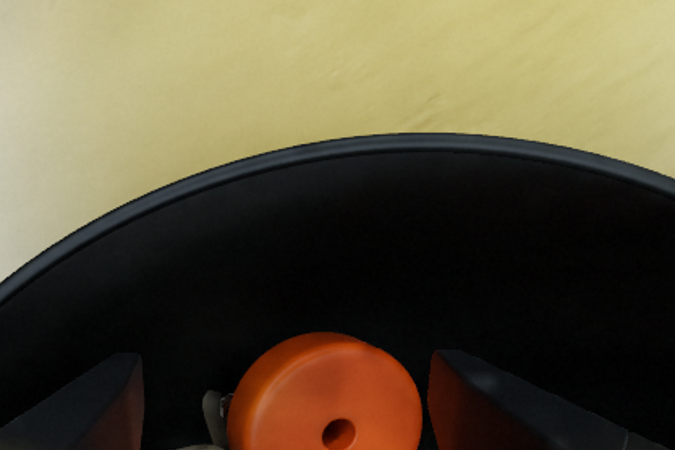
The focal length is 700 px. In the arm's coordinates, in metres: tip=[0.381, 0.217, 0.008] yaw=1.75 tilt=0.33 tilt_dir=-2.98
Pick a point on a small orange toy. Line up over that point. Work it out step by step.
Small orange toy: pixel (345, 413)
Where the gripper would land: (280, 367)
Gap right in the image ~ 0.012 m
Gap up in the image ~ -0.010 m
Image right, in the arm's axes = (cos(yaw), sin(yaw)) = (cos(1.75), sin(1.75)) = (-0.178, 0.984)
Image up, in the arm's axes = (-sin(yaw), cos(yaw)) = (-0.984, -0.178)
Move = gap right * image right + gap up * image up = 0.012 * (-0.178, 0.984) + (-0.010) * (-0.984, -0.178) = (0.008, 0.014) m
Goal = tip + move = (0.381, 0.217) + (0.008, 0.014) = (0.389, 0.231) m
Distance to move = sqrt(0.008**2 + 0.014**2) = 0.016 m
Lined up already (within 0.02 m)? 0.016 < 0.02, so yes
